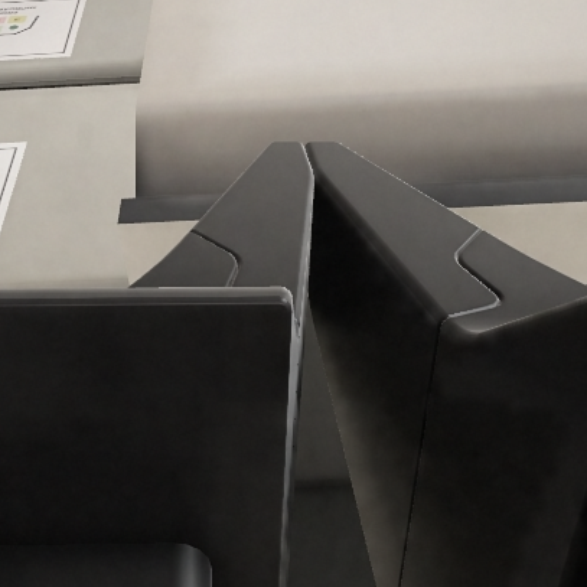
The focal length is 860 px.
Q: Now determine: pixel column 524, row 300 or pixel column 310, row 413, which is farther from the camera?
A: Pixel column 310, row 413.
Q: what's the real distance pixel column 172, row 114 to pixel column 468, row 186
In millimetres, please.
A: 61 millimeters.
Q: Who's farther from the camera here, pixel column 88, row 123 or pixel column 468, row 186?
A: Pixel column 88, row 123.
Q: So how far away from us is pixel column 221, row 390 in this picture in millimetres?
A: 39 millimeters.
